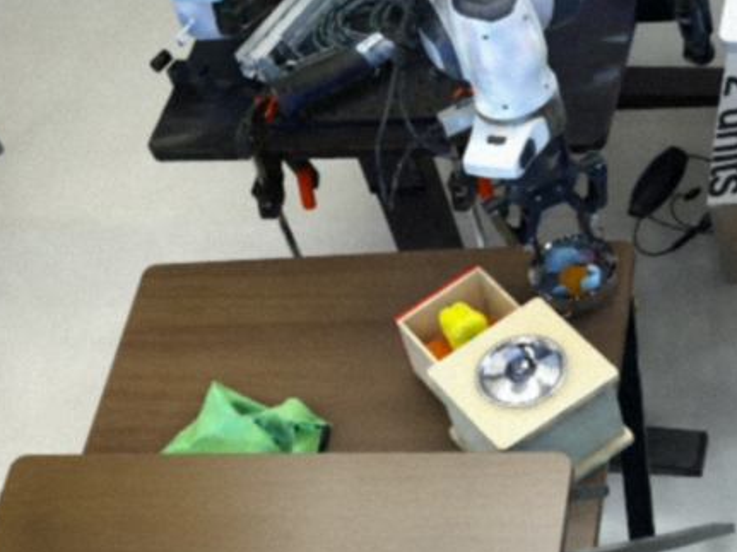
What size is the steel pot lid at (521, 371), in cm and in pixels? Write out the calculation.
Physical size ≈ 9.7 cm
Opposite edges: (475, 371), (567, 371)
Size in the image = 567 - 475 = 92 px
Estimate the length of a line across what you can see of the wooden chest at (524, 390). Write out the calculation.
Physical size ≈ 26.8 cm
Opposite edges: (449, 282), (584, 476)
Size in the image = √((584 - 449)² + (476 - 282)²) = 236 px
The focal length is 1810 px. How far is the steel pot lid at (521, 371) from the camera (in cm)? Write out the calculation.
Depth = focal length · physical size / size in the image = 1810 · 9.7 / 92 = 190.8 cm
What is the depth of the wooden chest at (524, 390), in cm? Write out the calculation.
Depth = focal length · physical size / size in the image = 1810 · 26.8 / 236 = 205.5 cm
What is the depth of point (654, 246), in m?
3.009
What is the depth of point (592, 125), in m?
2.121
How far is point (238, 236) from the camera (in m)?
3.346
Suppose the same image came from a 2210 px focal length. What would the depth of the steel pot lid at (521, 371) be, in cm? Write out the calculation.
Depth = focal length · physical size / size in the image = 2210 · 9.7 / 92 = 233.0 cm
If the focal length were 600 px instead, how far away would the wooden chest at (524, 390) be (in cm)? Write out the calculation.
Depth = focal length · physical size / size in the image = 600 · 26.8 / 236 = 68.1 cm
